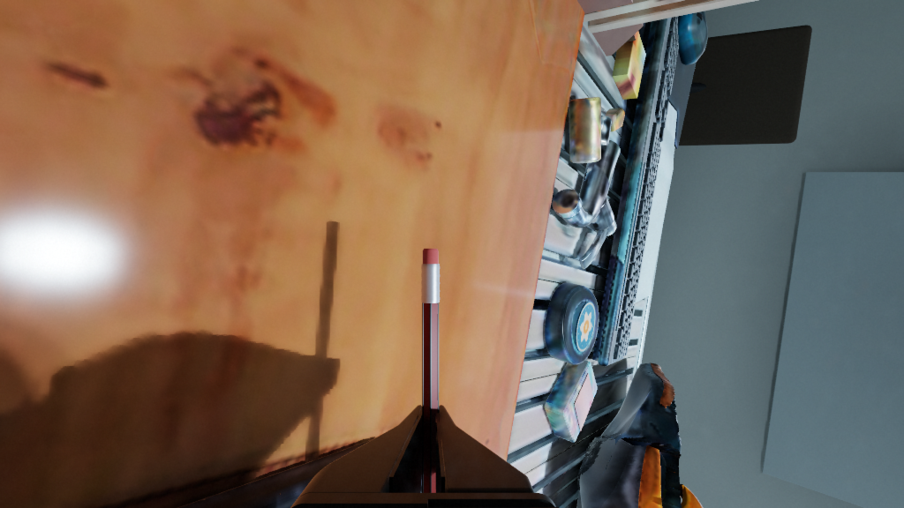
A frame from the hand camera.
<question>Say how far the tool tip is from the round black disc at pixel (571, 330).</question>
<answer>Distance from the claw tips to the round black disc at pixel (571, 330) is estimated at 24.8 cm.</answer>
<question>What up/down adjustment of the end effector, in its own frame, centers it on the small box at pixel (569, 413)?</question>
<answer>The up/down offset of the small box at pixel (569, 413) from the tool axis, in the tool frame, is 6.1 cm down.</answer>
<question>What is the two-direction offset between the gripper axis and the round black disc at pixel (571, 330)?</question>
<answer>Aligning the claw with the round black disc at pixel (571, 330) in the gripper's frame takes 11.8 cm to the right and 1.8 cm up.</answer>
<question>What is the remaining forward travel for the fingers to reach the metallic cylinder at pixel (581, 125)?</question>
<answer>The approach-axis offset between the TCP and the metallic cylinder at pixel (581, 125) is 17.6 cm.</answer>
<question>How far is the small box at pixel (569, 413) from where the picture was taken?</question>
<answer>The camera depth at the small box at pixel (569, 413) is 40.9 cm.</answer>
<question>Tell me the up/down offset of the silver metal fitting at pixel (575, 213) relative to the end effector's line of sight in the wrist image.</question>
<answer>In the end effector's frame, the silver metal fitting at pixel (575, 213)'s up/down displacement from the approach line is 11.9 cm up.</answer>
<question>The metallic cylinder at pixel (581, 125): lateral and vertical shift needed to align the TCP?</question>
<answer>Aligning the claw with the metallic cylinder at pixel (581, 125) in the gripper frame takes 11.9 cm to the right and 19.5 cm up.</answer>
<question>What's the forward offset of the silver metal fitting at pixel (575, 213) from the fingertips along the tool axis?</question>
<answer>Measured along the approach axis, the fingertips are short of the silver metal fitting at pixel (575, 213) by 18.1 cm.</answer>
